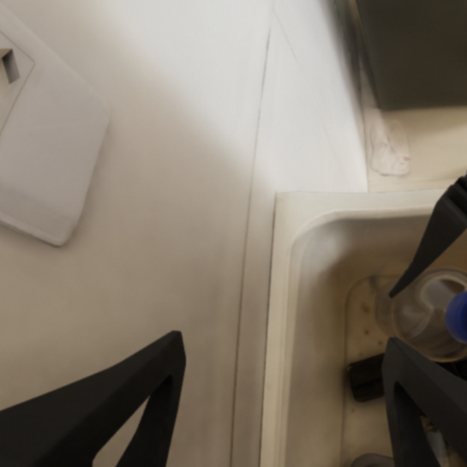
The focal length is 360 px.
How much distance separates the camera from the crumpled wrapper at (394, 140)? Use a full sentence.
The crumpled wrapper at (394, 140) appears at a camera distance of 1319 mm.
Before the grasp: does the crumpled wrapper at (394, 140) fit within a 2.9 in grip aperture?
No.
